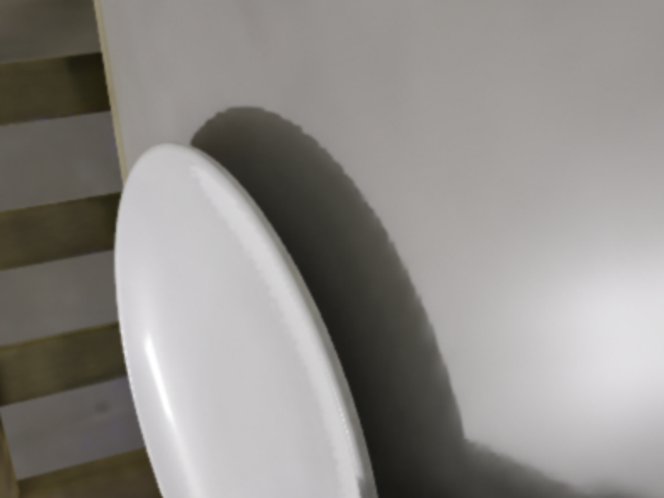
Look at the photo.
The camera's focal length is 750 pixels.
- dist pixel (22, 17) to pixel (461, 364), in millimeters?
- 1009 millimeters.
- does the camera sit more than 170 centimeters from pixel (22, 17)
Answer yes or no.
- No.
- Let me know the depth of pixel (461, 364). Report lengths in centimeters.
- 12 centimeters.
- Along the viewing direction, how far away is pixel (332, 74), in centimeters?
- 13 centimeters.
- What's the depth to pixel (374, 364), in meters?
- 0.14 meters.
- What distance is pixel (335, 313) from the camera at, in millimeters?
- 147 millimeters.
